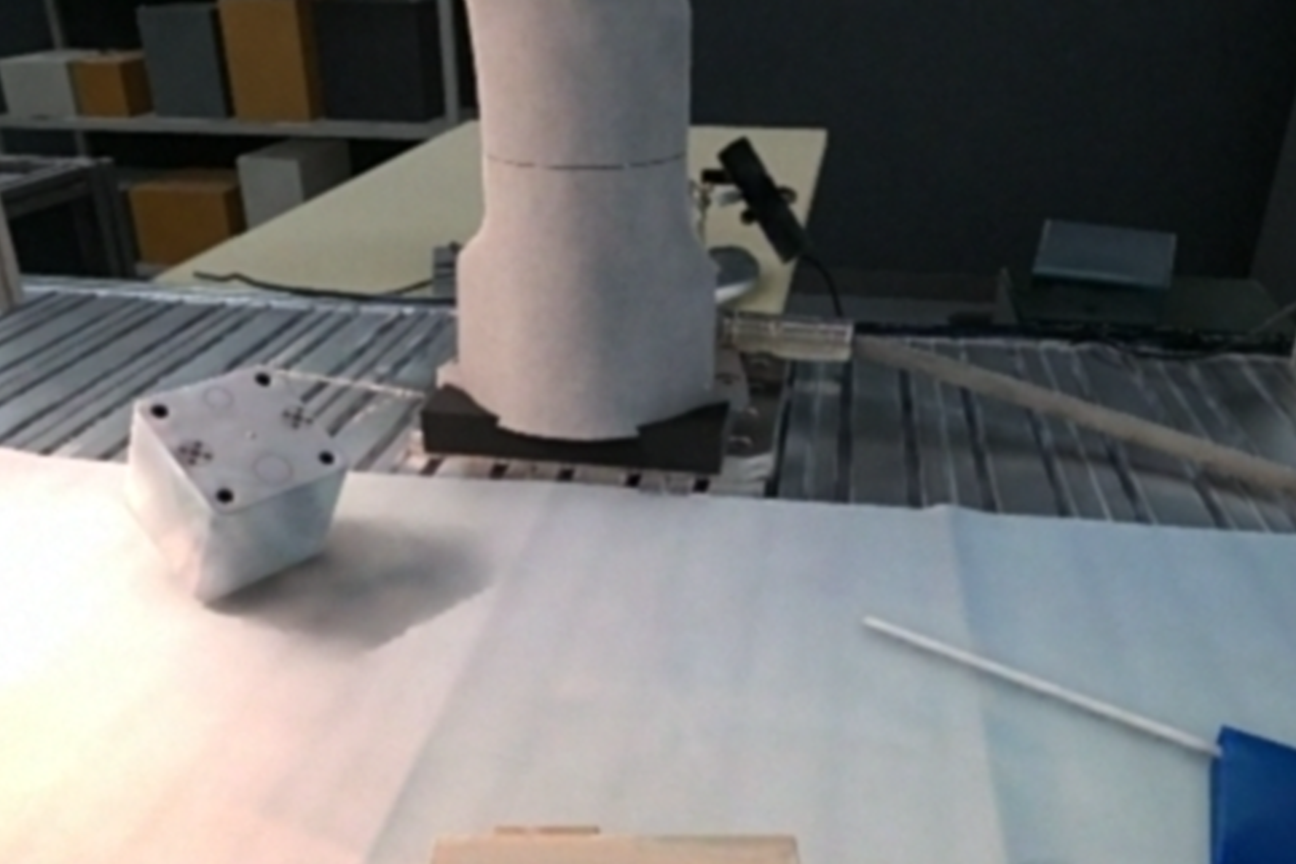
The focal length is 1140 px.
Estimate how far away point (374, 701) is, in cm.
47.3
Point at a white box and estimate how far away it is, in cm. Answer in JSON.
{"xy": [242, 492], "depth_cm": 50.2}
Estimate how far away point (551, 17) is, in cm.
53.3
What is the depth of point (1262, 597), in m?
0.543
